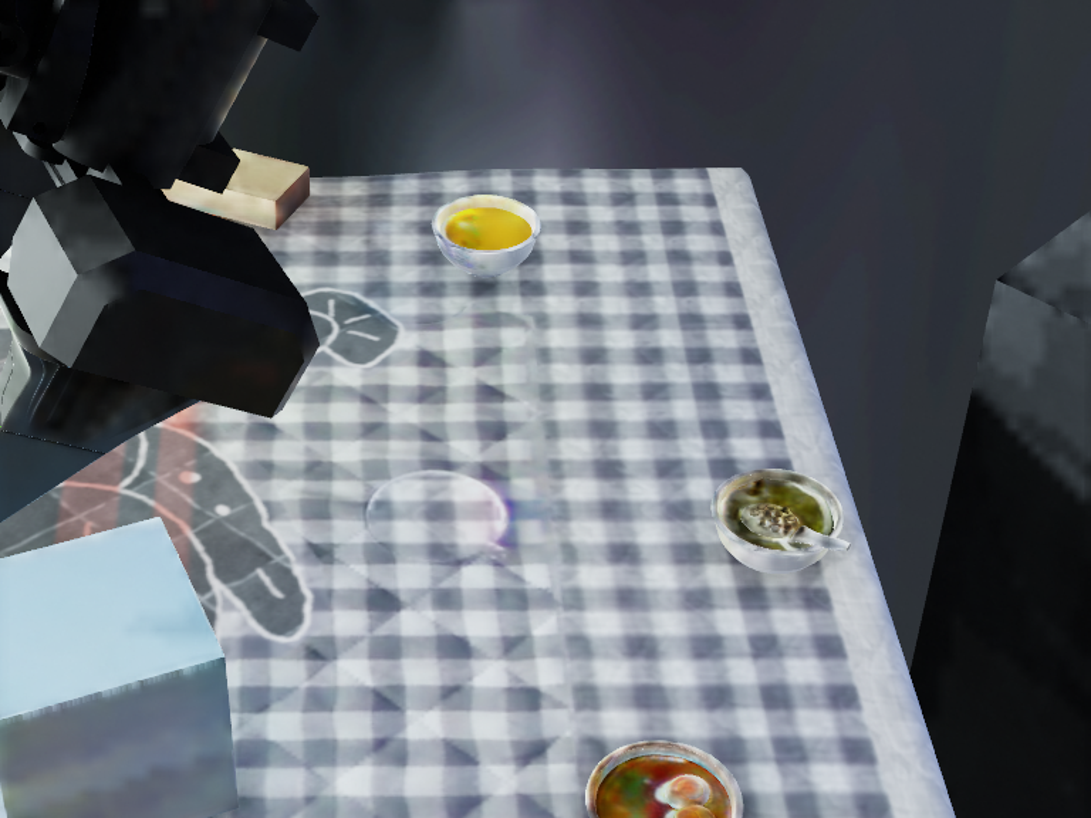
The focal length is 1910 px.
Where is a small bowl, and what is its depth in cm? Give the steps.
Pixel: (763, 538)
Edge pixels: (720, 538), (838, 499)
Span in pixels = √((838 − 720)² + (538 − 499)²) = 124 px
True span ≈ 4.1 cm
Distance from the camera = focal length × true span / span in pixels = 1910 × 4.1 / 124 = 63.2 cm
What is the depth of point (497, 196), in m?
0.743
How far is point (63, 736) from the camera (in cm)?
47.9
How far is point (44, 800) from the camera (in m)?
0.488
